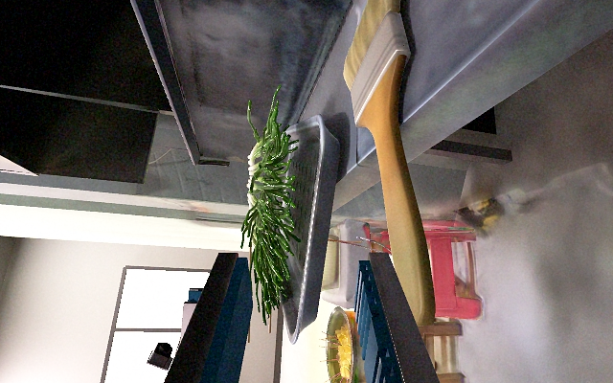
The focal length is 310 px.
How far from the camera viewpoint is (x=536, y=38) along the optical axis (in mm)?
100

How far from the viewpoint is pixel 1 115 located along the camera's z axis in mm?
709

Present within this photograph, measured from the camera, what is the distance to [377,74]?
0.167 m

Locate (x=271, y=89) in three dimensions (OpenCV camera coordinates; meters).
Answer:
(-0.045, -0.132, 0.395)

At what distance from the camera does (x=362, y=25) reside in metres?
0.189

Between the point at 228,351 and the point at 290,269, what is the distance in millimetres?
337

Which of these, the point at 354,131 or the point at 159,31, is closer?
the point at 354,131

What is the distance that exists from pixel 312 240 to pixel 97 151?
28.52 inches

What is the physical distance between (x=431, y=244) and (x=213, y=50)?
95.7 cm

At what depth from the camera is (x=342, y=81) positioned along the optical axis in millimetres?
270

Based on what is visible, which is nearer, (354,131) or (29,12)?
(354,131)

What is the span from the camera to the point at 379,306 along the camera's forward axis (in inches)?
2.98

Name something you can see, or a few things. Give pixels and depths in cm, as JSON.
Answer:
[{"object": "pink plastic stool", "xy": [442, 301], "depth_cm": 100.8}, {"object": "wooden handled brush", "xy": [387, 57], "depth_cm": 15.7}, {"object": "green onion skewer", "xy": [257, 248], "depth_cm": 34.9}]

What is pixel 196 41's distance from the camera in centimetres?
32.1

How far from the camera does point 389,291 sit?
78 millimetres

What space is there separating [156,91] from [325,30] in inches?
25.69

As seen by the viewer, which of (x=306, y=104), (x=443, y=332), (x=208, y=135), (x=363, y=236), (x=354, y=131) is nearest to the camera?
(x=354, y=131)

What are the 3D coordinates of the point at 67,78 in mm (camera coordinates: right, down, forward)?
(-586, -276, 749)
